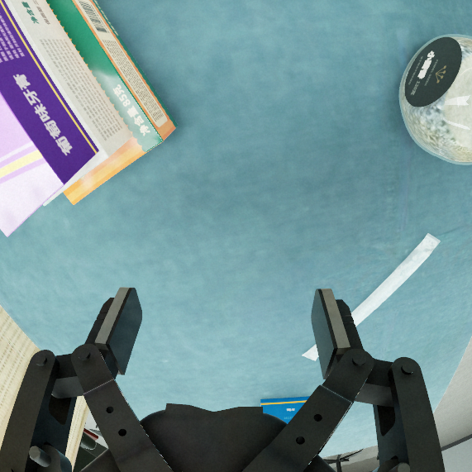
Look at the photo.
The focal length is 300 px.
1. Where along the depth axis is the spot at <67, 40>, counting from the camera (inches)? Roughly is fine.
~5 inches
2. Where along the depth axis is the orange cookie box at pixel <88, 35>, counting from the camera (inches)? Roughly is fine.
~5 inches
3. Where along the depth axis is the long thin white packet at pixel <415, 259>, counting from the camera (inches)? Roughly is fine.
~11 inches
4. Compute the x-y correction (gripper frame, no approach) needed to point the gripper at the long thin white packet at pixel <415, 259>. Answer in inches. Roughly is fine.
right: 8 inches and down: 3 inches
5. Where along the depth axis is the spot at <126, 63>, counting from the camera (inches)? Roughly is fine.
~7 inches
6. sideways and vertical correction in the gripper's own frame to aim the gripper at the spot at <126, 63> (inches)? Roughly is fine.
left: 3 inches and up: 4 inches
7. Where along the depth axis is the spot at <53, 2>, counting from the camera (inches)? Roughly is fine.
~5 inches
